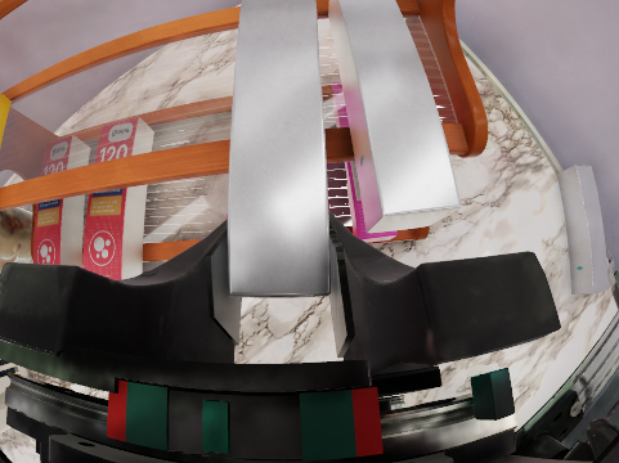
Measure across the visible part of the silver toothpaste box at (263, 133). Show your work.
Actual size: about 3.8 cm
Endpoints: (230, 133), (325, 133)
Apparent size = 325 - 230 = 95 px
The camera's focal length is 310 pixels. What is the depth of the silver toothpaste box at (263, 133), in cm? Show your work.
Distance from the camera = focal length * actual size / apparent size = 310 * 3.8 / 95 = 12.4 cm
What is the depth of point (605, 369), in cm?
26.6
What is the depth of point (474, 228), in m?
0.32
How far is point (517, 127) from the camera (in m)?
0.35
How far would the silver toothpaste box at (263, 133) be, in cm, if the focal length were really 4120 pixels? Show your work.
Distance from the camera = focal length * actual size / apparent size = 4120 * 3.8 / 95 = 164.8 cm
